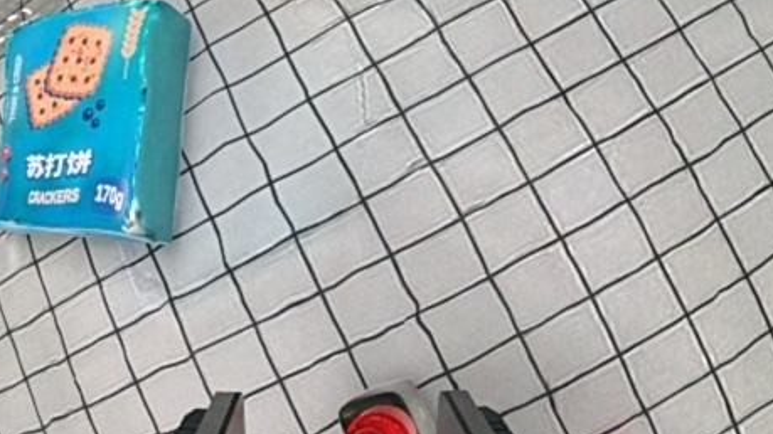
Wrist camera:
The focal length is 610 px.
1. vertical offset, wrist-cam image, gripper line to the blue cracker box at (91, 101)
In the tool frame, the up-or-down offset from the tool line to the blue cracker box is 108 mm up.
2. vertical offset, wrist-cam image, gripper line to the point at (393, 259)
In the tool frame, the up-or-down offset from the tool line to the point at (393, 259) is 10 mm up.
3. how much left or right till im lined up with the blue cracker box
The TCP must translate sideways to align with the blue cracker box, by 156 mm to the left.
4. How far is the blue cracker box in front of your fingers, counting only the gripper's forward direction?
The gripper's remaining advance to be level with the blue cracker box is 233 mm.
5. side-to-side offset of the point at (393, 259) from fingertips
To line the gripper up with the point at (393, 259), it needs to move 37 mm to the right.
